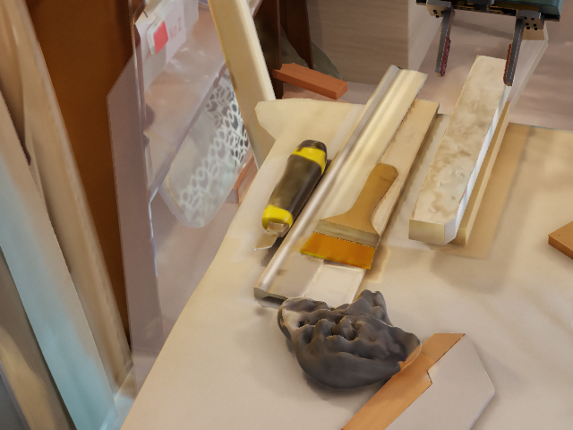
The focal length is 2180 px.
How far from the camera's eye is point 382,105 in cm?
236.5

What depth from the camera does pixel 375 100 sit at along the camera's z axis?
2.37m

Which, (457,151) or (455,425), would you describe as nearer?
(455,425)

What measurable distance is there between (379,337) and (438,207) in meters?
0.19

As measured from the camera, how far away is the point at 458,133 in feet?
7.39

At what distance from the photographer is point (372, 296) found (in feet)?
6.75

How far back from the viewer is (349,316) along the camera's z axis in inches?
79.97

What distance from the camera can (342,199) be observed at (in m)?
2.23

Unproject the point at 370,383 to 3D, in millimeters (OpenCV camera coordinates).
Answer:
(77, 156, 2007)

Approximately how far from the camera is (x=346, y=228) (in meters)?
2.19

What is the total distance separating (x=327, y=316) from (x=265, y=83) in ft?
3.57

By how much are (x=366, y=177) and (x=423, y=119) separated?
0.13 metres

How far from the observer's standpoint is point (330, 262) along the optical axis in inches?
84.85

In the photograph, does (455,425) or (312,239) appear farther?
(312,239)

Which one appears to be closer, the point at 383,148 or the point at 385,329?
the point at 385,329

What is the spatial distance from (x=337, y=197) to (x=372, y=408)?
1.043 ft

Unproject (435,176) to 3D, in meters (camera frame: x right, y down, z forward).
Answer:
(0.150, -0.039, 2.195)

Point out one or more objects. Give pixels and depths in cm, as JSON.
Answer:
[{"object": "wide paint brush", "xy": [348, 236], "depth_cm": 217.8}, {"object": "long moulding", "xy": [329, 193], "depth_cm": 224.1}, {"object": "pale wooden board", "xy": [465, 231], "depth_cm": 216.9}]
